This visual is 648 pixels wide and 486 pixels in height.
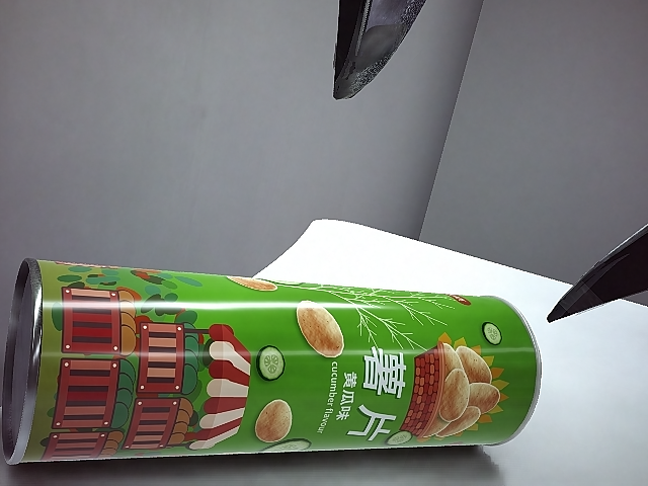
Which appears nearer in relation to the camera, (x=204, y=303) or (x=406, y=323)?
(x=204, y=303)

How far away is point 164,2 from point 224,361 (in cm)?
77.9

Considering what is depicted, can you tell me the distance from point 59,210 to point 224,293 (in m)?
0.643

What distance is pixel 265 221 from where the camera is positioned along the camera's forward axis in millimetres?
1526

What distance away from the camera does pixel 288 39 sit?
135.6cm

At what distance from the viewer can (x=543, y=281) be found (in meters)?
0.727

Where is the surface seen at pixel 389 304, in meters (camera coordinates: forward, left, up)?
(0.297, -0.026, -0.025)

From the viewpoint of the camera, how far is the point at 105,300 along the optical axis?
0.239 meters

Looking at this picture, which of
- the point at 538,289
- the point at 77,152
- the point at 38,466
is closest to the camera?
the point at 38,466

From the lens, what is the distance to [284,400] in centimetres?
25.9

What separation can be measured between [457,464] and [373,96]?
1831 millimetres

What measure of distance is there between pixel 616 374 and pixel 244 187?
949 millimetres

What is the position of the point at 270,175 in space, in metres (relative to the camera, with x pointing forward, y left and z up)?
(1.477, 0.106, 0.134)

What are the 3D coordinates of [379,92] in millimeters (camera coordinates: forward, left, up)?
(2135, -159, 434)

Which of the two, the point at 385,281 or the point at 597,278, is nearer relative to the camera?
the point at 597,278

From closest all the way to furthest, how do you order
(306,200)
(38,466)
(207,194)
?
(38,466)
(207,194)
(306,200)

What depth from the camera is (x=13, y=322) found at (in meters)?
0.277

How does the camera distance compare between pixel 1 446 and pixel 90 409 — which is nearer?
pixel 90 409

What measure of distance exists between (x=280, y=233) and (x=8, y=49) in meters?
0.982

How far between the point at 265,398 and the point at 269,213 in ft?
4.227

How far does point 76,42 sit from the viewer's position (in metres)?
0.789

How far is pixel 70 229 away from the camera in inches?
34.53

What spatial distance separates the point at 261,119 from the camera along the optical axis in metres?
1.346
